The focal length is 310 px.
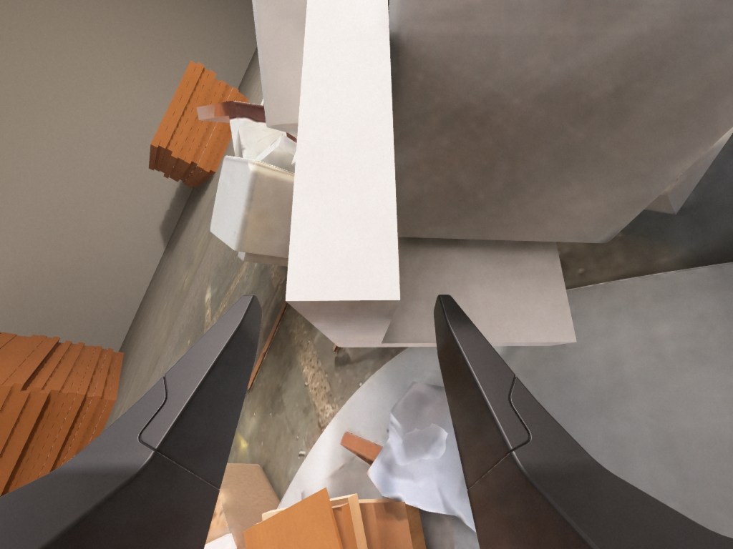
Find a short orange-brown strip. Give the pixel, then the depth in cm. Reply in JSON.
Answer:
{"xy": [359, 444], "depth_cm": 36.4}

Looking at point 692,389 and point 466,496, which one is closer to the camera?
point 692,389

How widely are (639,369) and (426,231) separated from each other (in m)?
0.170

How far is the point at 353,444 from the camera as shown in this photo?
371 mm

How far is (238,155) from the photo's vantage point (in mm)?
740

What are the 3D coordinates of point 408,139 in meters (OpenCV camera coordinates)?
(0.019, -0.063, 0.144)

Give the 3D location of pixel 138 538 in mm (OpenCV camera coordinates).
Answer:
(-43, 50, 59)

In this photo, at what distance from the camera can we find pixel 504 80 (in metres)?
0.120

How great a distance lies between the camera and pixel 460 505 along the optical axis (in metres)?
0.234

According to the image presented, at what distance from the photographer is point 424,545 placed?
0.841ft

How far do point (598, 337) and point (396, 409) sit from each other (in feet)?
0.606

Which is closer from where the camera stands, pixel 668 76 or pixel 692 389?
pixel 668 76

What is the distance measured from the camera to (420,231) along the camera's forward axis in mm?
200

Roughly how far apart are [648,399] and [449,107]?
0.220 meters

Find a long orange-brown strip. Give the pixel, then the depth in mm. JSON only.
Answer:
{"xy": [271, 337], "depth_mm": 693}

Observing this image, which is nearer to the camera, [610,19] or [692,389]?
[610,19]

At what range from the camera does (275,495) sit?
0.477 metres

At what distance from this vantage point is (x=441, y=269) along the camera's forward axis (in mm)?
210

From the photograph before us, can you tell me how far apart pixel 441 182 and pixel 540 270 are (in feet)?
0.332
